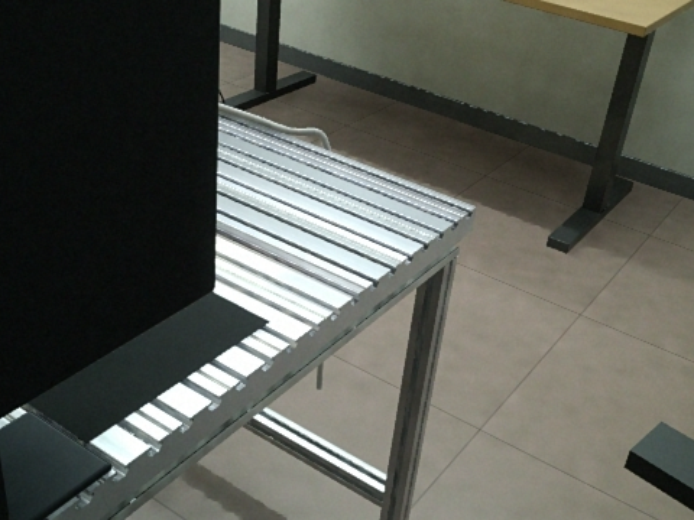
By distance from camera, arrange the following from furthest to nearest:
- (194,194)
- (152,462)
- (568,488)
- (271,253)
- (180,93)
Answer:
1. (568,488)
2. (271,253)
3. (152,462)
4. (194,194)
5. (180,93)

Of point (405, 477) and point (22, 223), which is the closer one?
point (22, 223)

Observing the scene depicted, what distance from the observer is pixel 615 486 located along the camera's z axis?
1.849 meters

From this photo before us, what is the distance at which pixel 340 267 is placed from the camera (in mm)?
1085

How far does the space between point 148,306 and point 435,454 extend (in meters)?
1.265

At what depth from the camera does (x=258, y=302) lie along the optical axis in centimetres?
99.0

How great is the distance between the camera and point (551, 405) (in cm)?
205.7

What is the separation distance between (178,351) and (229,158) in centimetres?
47.1

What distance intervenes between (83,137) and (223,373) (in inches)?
13.61

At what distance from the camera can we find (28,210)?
583 mm

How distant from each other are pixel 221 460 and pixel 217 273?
2.880 feet

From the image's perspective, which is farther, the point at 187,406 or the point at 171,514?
the point at 171,514

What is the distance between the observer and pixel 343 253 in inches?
43.24

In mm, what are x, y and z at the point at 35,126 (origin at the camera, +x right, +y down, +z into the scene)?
(-199, -85, 562)

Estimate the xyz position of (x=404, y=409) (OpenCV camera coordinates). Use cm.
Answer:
(9.2, 24.0, 141.1)

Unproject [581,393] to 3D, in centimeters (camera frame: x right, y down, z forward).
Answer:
(56.4, 32.1, 210.4)

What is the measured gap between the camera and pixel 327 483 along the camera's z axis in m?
1.781

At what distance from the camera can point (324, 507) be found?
1.725 metres

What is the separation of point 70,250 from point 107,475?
22.5 centimetres

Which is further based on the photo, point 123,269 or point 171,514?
point 171,514

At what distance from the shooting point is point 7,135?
54.7 cm

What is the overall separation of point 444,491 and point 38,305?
131.6 centimetres

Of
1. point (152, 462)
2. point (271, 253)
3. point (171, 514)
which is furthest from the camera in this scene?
point (171, 514)
